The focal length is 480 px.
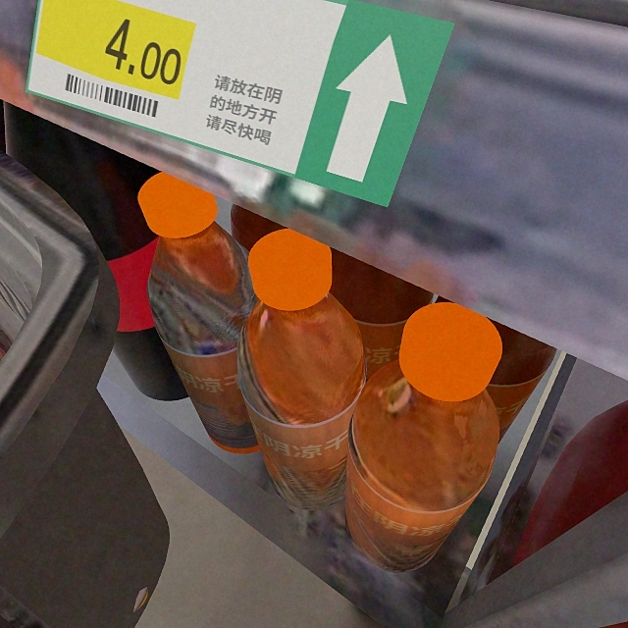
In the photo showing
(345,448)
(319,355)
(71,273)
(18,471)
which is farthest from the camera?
(345,448)

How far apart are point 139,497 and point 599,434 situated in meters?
0.329

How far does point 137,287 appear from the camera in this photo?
0.336m

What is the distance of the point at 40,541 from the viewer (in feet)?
0.784

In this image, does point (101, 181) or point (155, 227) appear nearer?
point (155, 227)

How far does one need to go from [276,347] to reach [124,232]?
136 millimetres

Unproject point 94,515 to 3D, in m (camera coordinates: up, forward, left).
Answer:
(-0.118, 0.282, 0.128)

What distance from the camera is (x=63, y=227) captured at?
8.56 inches

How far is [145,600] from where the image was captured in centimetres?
42.4

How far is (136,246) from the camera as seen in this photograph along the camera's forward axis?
0.313m

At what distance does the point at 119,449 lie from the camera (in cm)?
30.6

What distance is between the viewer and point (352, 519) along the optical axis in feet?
1.070

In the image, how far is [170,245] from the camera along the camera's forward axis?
26.1 cm

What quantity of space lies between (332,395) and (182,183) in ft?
0.445

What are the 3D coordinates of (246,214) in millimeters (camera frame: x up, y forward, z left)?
(66, 320, 45)

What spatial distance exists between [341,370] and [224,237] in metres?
0.101

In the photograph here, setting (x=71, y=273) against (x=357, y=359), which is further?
(x=357, y=359)
